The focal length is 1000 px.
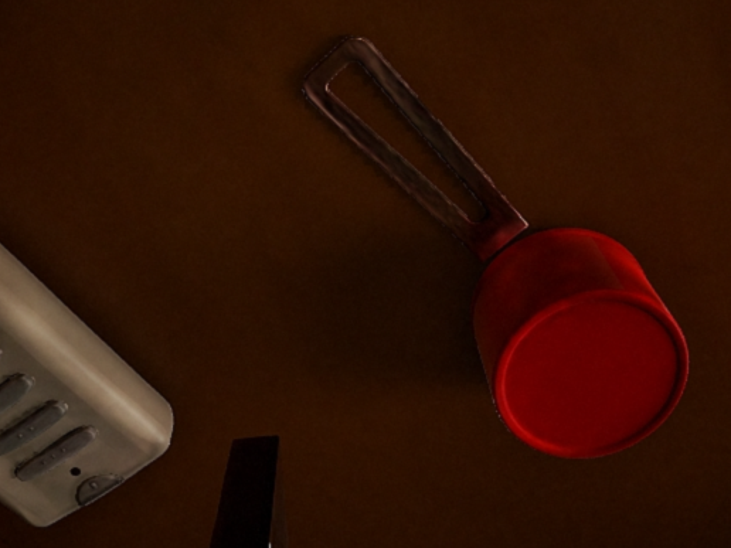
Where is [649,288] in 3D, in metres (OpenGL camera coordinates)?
(0.071, -0.004, -0.250)

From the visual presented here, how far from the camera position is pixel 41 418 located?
25.9 centimetres

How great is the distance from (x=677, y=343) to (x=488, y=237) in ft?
0.184

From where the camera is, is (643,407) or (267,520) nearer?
(267,520)

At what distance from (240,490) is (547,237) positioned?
15.0cm

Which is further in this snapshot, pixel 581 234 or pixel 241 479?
pixel 581 234

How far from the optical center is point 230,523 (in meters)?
0.128

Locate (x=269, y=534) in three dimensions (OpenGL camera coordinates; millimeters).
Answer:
(-12, -32, -125)

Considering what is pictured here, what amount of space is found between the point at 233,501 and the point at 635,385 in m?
0.143

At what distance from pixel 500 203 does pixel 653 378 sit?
59 millimetres

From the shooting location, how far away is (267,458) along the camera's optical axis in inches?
5.66

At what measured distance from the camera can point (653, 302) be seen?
23.9 cm

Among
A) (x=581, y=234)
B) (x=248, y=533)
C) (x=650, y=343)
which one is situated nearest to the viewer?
(x=248, y=533)

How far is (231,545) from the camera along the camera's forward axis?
12.2 cm

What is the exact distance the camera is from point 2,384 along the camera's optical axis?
0.835 ft

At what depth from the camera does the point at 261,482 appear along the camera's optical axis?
0.137m

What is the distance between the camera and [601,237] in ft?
0.874

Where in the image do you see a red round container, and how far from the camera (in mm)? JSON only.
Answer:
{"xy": [608, 344], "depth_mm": 243}
